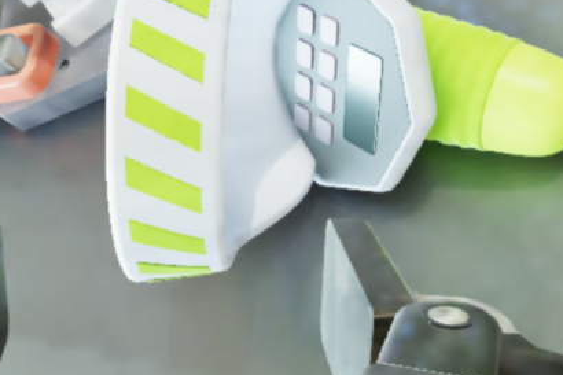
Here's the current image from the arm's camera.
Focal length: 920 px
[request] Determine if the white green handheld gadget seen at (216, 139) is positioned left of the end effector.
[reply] No
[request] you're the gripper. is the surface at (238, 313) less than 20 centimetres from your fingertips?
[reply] Yes
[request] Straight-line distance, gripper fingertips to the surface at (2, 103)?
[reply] 24.0 centimetres
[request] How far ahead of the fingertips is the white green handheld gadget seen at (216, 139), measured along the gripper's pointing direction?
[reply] 5.6 centimetres
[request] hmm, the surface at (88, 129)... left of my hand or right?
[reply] Left
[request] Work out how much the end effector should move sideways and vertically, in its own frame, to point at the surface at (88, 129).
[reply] Left: 3.2 centimetres; down: 2.7 centimetres
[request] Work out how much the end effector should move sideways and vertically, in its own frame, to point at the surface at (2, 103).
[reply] Left: 6.9 centimetres; down: 2.1 centimetres
